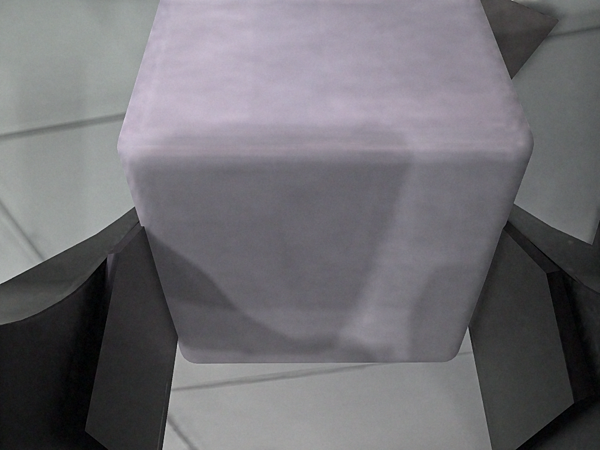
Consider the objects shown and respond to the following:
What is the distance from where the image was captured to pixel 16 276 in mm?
94

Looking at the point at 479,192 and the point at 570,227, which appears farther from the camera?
the point at 570,227

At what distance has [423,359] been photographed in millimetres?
147

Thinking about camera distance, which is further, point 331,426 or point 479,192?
point 331,426

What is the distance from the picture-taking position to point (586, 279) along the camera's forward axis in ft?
0.288

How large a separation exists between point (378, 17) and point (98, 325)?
0.078 metres

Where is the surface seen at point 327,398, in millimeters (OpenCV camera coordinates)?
(43, 270, 945)

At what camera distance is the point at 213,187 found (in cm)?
10.3

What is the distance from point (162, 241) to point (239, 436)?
99.1 cm

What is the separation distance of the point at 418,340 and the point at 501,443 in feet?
0.094

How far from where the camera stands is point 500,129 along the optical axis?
9.7 centimetres

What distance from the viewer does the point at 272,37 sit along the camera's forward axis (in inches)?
4.55

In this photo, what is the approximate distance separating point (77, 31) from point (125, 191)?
0.178m

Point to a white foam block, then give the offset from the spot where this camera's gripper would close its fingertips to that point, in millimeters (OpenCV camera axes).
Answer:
(321, 218), offset (-1, 10, -38)

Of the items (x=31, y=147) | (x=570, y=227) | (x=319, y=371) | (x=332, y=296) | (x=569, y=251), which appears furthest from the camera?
(x=319, y=371)

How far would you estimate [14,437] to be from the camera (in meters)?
0.070

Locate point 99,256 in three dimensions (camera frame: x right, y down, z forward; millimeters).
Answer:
(-33, 5, 101)

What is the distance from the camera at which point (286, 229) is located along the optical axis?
4.36 inches
